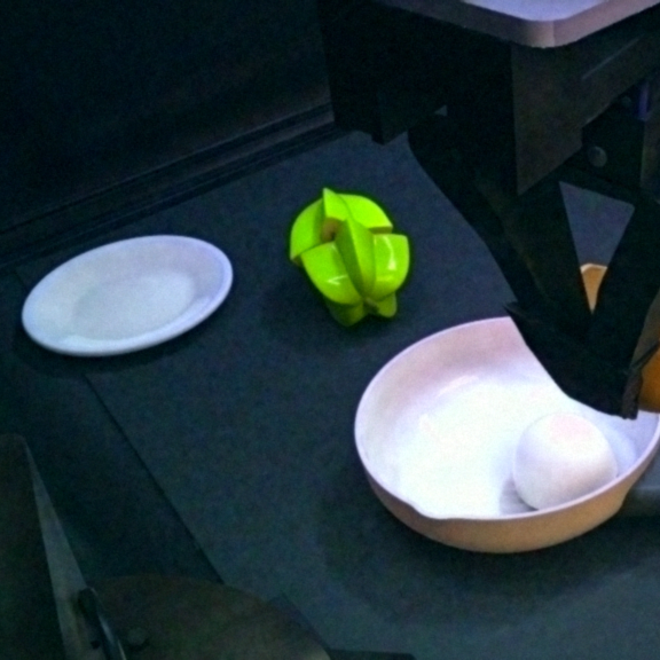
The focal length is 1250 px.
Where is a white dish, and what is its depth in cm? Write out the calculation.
Pixel: (115, 293)
Edge pixels: (23, 325), (231, 266)
Apparent size = √((231 - 23)² + (325 - 266)²) = 216 px
Real size ≈ 10.0 cm
Depth = focal length × real size / apparent size = 1250 × 10.0 / 216 = 57.9 cm
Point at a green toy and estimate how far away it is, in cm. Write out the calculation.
Pixel: (367, 260)
Edge pixels: (339, 227), (392, 314)
Apparent size = √((392 - 339)² + (314 - 227)²) = 102 px
Real size ≈ 4.7 cm
Depth = focal length × real size / apparent size = 1250 × 4.7 / 102 = 57.6 cm
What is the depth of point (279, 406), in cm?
53.3
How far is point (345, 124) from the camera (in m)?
0.18
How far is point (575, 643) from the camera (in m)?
0.41
